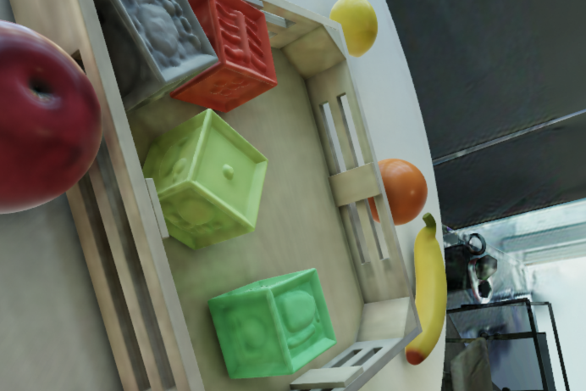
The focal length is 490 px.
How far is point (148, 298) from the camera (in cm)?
24.7
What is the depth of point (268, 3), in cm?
35.9
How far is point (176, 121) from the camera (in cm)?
32.7
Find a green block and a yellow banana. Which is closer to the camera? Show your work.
Green block: pixel (276, 310), depth ≈ 28.5 cm
Yellow banana: pixel (431, 317), depth ≈ 55.1 cm
Comparison: 28.5 < 55.1
Answer: green block
